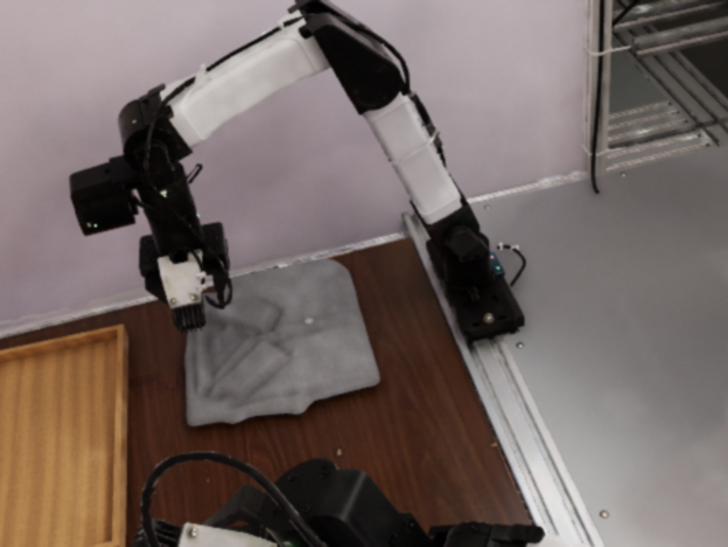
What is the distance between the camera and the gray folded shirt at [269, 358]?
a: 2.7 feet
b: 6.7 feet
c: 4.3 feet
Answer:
c
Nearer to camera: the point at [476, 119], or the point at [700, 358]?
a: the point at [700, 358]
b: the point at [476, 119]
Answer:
a
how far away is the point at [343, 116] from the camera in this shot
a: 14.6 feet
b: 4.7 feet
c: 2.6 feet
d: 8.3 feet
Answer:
b
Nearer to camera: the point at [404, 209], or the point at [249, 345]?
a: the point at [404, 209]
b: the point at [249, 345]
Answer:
b
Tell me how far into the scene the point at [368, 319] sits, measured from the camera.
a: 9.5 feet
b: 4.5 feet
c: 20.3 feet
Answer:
b
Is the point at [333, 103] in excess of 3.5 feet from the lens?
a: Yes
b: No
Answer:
a
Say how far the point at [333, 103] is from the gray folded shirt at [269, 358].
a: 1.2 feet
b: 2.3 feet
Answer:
a
